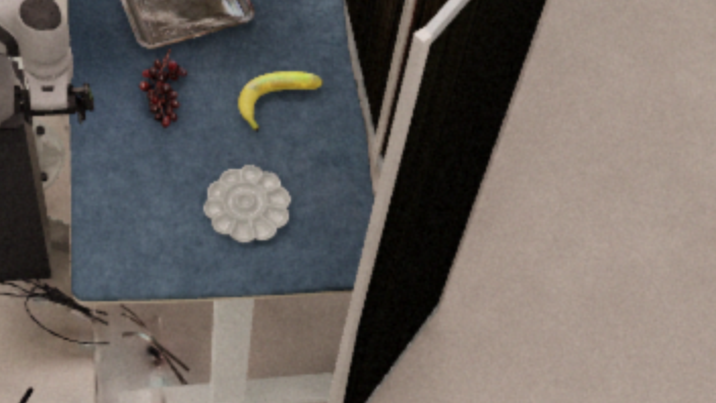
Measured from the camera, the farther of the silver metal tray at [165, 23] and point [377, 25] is point [377, 25].
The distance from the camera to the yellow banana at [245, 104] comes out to 10.0 feet.
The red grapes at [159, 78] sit 10.0 feet from the camera.
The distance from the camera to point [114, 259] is 9.4 feet.
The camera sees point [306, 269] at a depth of 9.5 feet.
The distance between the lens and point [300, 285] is 9.5 feet.
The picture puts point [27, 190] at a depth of 10.7 feet.
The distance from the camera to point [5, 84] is 9.6 feet.
